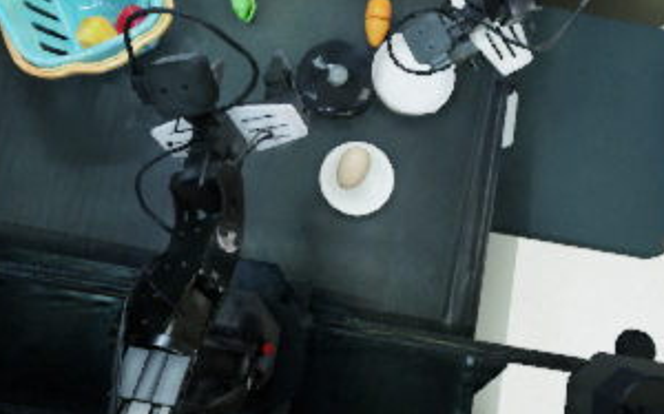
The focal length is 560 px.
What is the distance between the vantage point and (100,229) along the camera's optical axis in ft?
2.493

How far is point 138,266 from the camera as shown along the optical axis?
759 mm

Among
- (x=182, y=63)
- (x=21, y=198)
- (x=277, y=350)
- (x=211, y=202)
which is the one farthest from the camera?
(x=21, y=198)

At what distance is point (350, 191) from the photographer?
2.514 ft

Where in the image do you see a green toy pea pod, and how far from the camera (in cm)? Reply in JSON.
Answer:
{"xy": [237, 3], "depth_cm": 75.7}

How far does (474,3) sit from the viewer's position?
1.942 ft

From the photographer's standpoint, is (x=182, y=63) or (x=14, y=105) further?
(x=14, y=105)

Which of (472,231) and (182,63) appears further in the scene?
(472,231)

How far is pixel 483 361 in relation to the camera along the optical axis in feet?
2.473

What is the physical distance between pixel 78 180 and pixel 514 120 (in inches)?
28.49

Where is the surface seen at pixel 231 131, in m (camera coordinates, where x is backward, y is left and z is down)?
(-0.516, 0.092, -0.070)

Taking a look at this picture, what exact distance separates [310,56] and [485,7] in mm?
274

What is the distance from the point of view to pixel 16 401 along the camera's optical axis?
2.444ft

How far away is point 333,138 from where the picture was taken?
775mm

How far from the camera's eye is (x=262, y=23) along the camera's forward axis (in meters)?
0.786

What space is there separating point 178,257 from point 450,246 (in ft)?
1.378

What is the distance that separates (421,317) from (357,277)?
0.101m

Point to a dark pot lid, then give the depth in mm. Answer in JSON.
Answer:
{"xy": [333, 67], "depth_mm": 751}

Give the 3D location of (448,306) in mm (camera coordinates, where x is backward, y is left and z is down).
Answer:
(-755, -157, 132)
